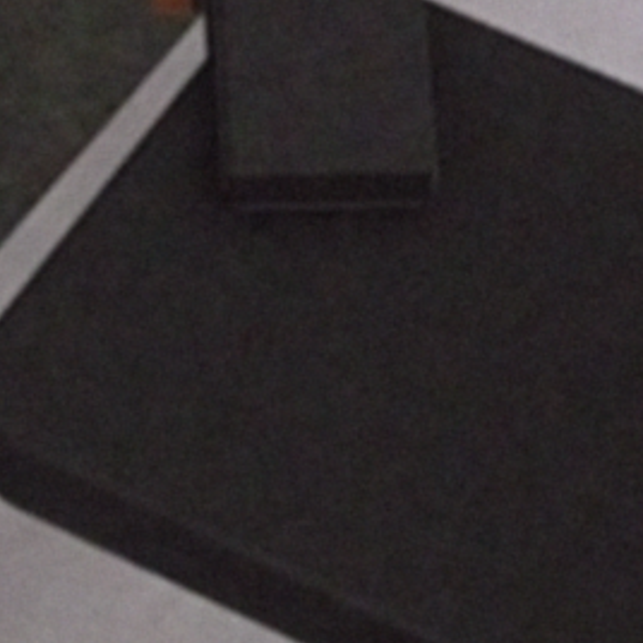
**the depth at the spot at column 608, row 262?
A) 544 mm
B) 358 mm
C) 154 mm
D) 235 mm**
A

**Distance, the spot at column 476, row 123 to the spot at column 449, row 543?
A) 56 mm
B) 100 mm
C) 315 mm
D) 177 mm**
A

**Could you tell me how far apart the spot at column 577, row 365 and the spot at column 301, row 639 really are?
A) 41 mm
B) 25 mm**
A

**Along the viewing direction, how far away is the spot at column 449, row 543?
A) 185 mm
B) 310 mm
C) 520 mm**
C

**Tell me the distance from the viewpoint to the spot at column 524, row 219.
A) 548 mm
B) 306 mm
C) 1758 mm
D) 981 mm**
A

